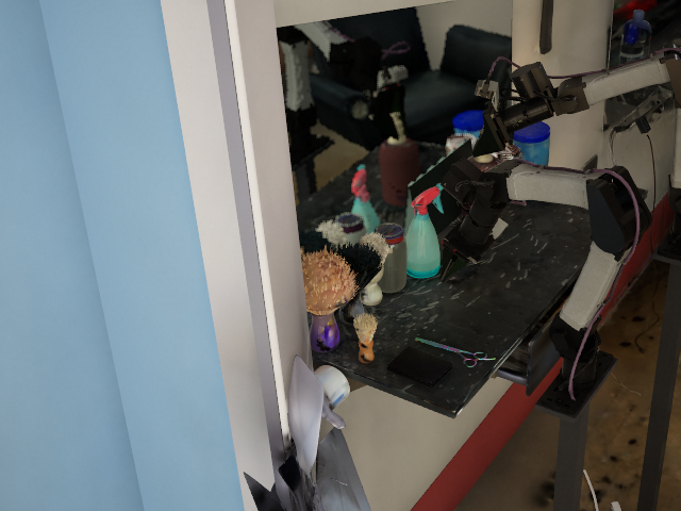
What's the distance to the large fluffy brush at (326, 267) from the camera position?
A) 130 centimetres
B) 318 centimetres
C) 203 centimetres
C
What's the distance to pixel (110, 257) from the camera position?
A) 318 centimetres
B) 226 centimetres
B
What's the distance to the teal trigger spray bottle at (430, 257) from the camera position?
A) 693 centimetres
B) 233 centimetres
C) 402 centimetres
B
